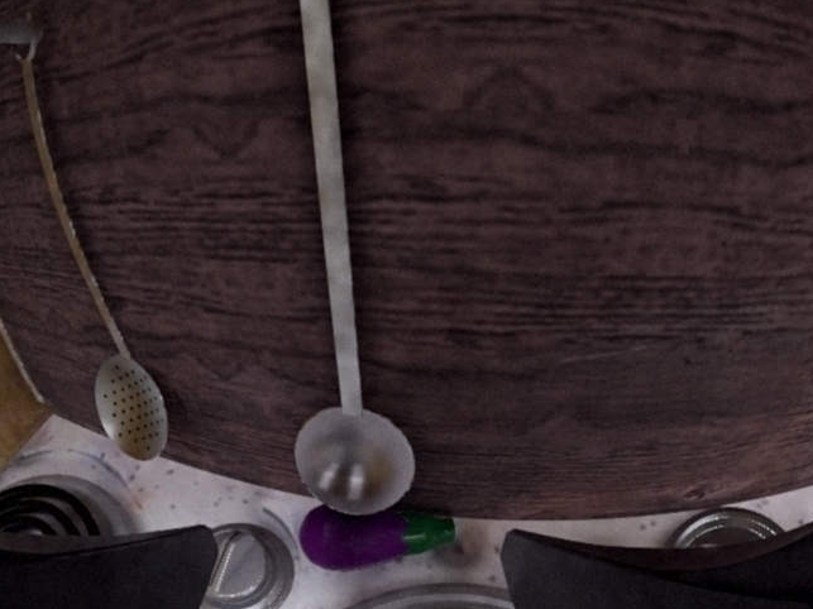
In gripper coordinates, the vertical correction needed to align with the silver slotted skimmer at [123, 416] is 0.035 m down.
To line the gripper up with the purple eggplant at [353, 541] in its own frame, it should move 0.004 m to the left and 0.058 m down.
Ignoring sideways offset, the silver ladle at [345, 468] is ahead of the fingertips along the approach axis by 0.063 m.
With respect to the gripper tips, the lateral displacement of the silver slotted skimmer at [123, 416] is 0.124 m to the left.
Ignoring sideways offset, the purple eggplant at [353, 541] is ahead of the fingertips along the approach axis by 0.048 m.
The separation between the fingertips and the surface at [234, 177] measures 0.111 m.
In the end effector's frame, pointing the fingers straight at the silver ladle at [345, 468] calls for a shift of 0.007 m to the left and 0.028 m down.
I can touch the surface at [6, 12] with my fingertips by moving 0.147 m to the left, 0.160 m up and 0.067 m forward.
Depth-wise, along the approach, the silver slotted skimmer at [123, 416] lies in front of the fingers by 0.093 m.
